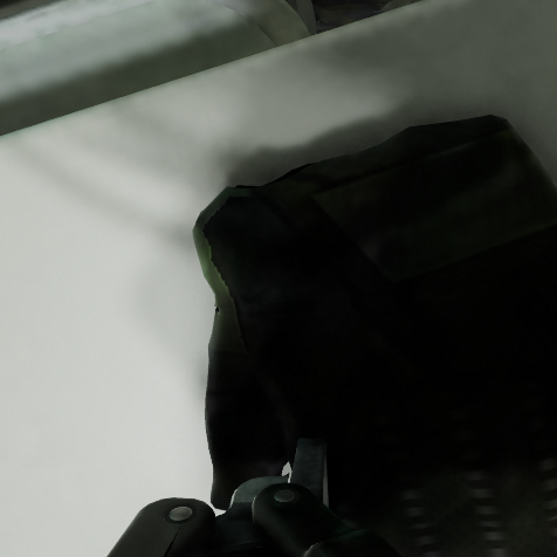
please estimate depth for the surface at x=475, y=188
[inches] -> Around 5.2 in
how far apart the surface at x=137, y=295 and the surface at x=404, y=431
[inches] -> Around 3.2 in
depth of the surface at x=137, y=295
[inches] -> Around 6.8 in
Find the distance between the surface at x=187, y=412 and the surface at x=475, y=188. [inches] -> Around 4.0 in
What's the depth to the surface at x=496, y=183? [inches] -> Around 5.2 in
I want to know how far the surface at x=187, y=412 is from the camera. [inches] -> Around 7.0 in
Could you estimate how far the surface at x=138, y=448 is from the camera? [inches] -> Around 7.1 in
